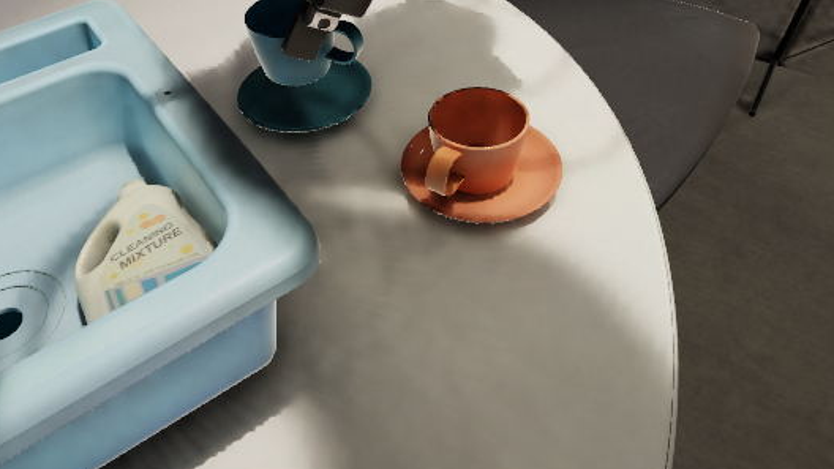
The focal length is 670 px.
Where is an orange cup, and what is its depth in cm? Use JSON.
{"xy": [477, 158], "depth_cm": 37.0}
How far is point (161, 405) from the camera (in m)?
0.28
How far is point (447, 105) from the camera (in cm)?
40.8
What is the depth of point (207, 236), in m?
0.31
